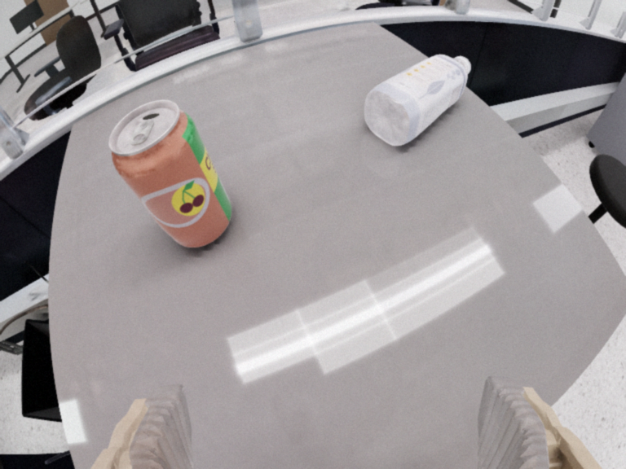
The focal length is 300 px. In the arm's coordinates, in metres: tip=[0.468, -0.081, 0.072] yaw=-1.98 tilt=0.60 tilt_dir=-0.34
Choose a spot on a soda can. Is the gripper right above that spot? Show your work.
Soda can: at (178, 194)
Going straight down, the gripper lands at: (331, 396)
Offset right in the image ≈ -0.102 m
Offset up in the image ≈ 0.126 m
Image right, in the arm's axes = (cos(yaw), sin(yaw)) = (cos(-1.98), sin(-1.98)) = (-0.398, -0.917)
Image up, in the arm's axes = (-sin(yaw), cos(yaw)) = (0.917, -0.398)
Move = offset right * image right + offset up * image up = -0.102 * (-0.398, -0.917) + 0.126 * (0.917, -0.398) = (0.156, 0.043) m
Goal = tip + move = (0.468, -0.081) + (0.156, 0.043) = (0.624, -0.038) m
Length of the move = sqrt(0.156^2 + 0.043^2) = 0.162 m
Lined up (within 0.02 m)? 0.162 >= 0.02, so no
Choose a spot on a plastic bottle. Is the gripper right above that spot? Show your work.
Plastic bottle: at (397, 103)
Going straight down, the gripper lands at: (331, 396)
Offset right in the image ≈ 0.072 m
Offset up in the image ≈ 0.245 m
Image right, in the arm's axes = (cos(yaw), sin(yaw)) = (cos(-1.98), sin(-1.98)) = (-0.398, -0.917)
Image up, in the arm's axes = (-sin(yaw), cos(yaw)) = (0.917, -0.398)
Move = offset right * image right + offset up * image up = 0.072 * (-0.398, -0.917) + 0.245 * (0.917, -0.398) = (0.196, -0.164) m
Goal = tip + move = (0.468, -0.081) + (0.196, -0.164) = (0.664, -0.245) m
Length of the move = sqrt(0.196^2 + (-0.164)^2) = 0.256 m
Lined up (within 0.02 m)? 0.256 >= 0.02, so no
